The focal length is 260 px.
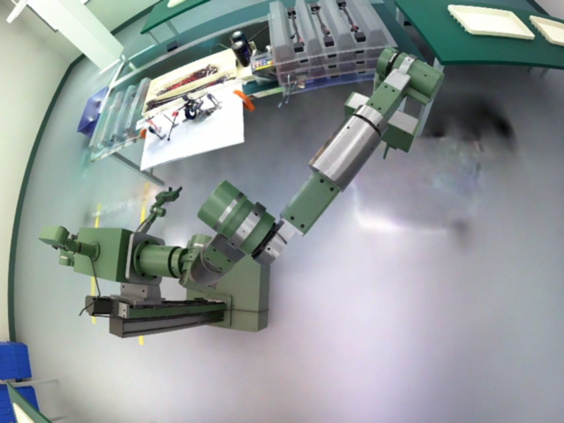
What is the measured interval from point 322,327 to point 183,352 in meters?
1.10

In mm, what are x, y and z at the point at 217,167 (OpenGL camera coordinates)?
(-532, 368, -2070)

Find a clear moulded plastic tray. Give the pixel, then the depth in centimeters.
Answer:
[108, 125], 133.5 centimeters

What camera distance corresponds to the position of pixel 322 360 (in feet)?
4.77

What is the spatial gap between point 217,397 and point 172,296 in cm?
87.0

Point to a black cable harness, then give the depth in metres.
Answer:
(313, 7), 0.950 metres

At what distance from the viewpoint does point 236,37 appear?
43.37 inches

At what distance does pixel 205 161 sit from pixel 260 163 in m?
0.51

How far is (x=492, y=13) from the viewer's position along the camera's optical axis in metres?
0.94

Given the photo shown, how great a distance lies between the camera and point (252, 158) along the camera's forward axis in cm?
200.5

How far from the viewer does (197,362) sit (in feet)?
5.40

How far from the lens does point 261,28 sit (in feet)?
4.35

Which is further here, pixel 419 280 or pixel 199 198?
pixel 199 198

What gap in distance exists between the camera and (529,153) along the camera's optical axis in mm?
1399

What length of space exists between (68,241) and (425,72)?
89.5cm

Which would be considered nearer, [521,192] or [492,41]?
[492,41]

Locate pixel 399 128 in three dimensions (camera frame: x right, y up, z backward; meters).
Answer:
(0.224, 0.157, -0.439)

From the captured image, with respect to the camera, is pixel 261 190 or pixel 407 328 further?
pixel 261 190

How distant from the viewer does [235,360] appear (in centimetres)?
158.7
